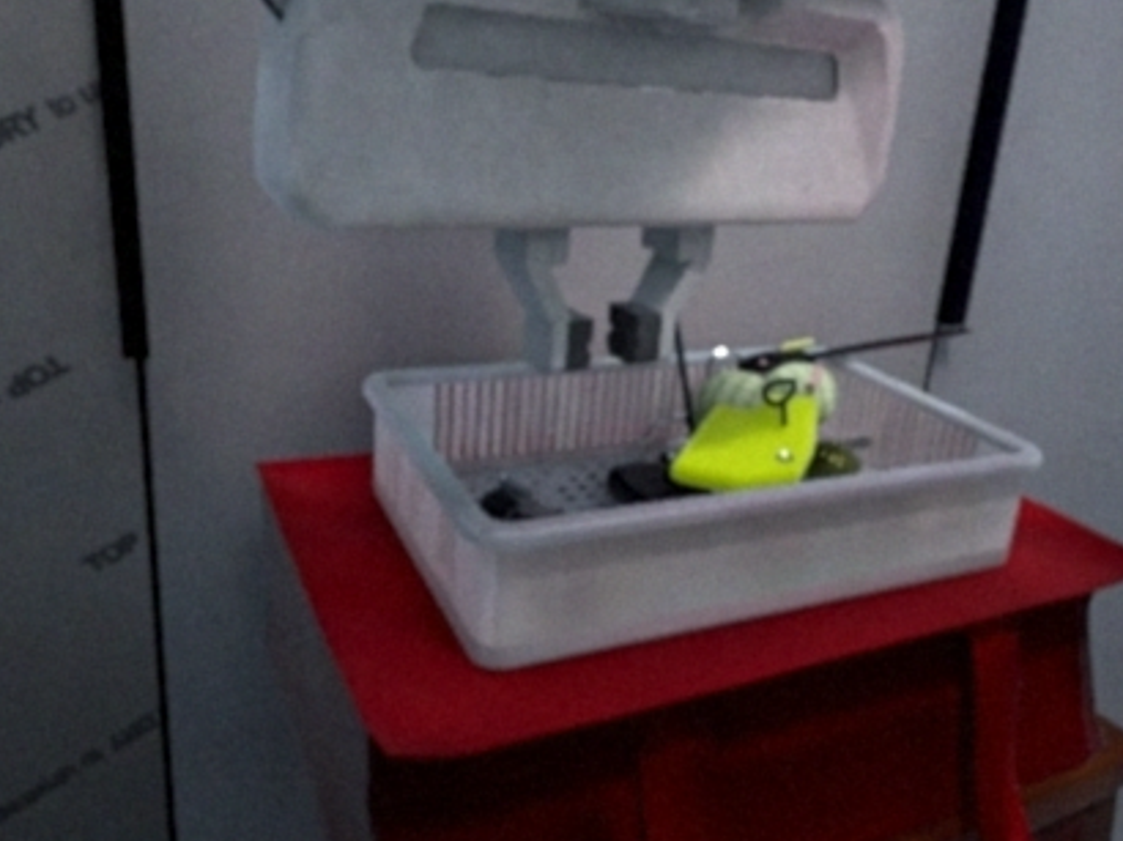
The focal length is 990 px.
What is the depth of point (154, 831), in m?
0.473
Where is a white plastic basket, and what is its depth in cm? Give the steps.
Pixel: (918, 508)
Endpoints: (392, 522), (1021, 485)
Size in the image = √((1021 − 392)² + (522 − 485)²) = 630 px
Real size ≈ 23.9 cm
Depth = focal length × real size / size in the image = 990 × 23.9 / 630 = 37.6 cm
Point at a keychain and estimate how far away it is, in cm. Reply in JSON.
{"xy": [724, 445], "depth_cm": 38.8}
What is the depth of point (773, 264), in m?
0.539
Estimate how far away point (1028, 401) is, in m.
0.675
